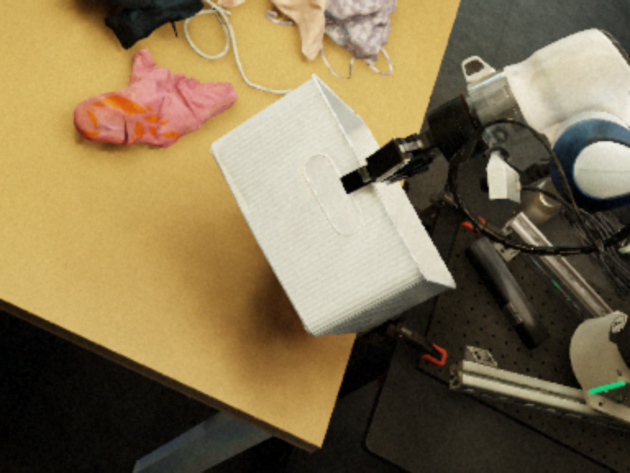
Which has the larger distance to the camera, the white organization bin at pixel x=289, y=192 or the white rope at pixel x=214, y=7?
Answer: The white rope.
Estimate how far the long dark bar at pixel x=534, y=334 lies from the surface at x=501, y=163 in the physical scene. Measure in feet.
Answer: 2.2 ft.
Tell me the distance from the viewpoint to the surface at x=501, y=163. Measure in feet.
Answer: 4.4 ft.
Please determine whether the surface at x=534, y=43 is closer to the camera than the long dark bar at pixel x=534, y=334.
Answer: No.
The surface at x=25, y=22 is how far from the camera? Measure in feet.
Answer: 5.8 ft.
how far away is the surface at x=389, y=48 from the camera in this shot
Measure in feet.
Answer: 6.8 ft.
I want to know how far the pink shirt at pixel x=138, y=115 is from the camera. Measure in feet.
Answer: 5.7 ft.
